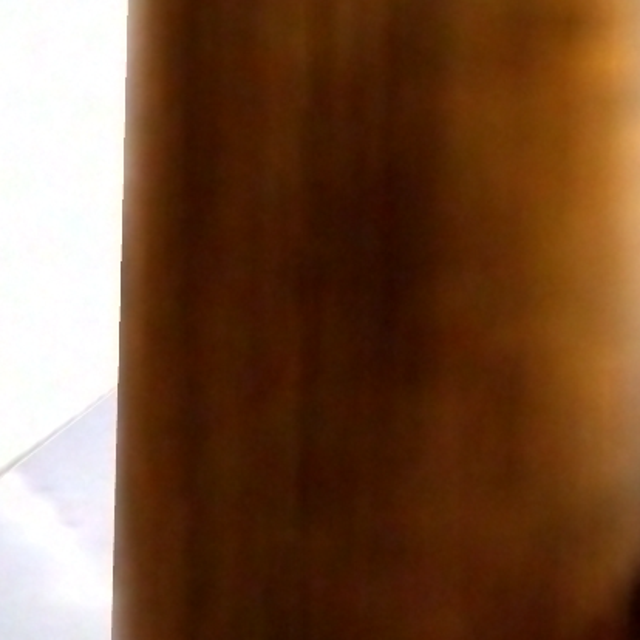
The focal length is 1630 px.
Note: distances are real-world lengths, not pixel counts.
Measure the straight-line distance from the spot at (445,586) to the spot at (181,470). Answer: 1.3 centimeters
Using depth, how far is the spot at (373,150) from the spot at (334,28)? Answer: 0.5 centimeters
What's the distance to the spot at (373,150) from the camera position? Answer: 6.9 centimeters
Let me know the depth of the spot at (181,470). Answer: 7.6 centimeters
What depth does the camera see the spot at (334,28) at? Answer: 6.9 centimeters
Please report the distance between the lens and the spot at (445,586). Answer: 7.4 centimeters
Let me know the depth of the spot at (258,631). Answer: 7.5 centimeters
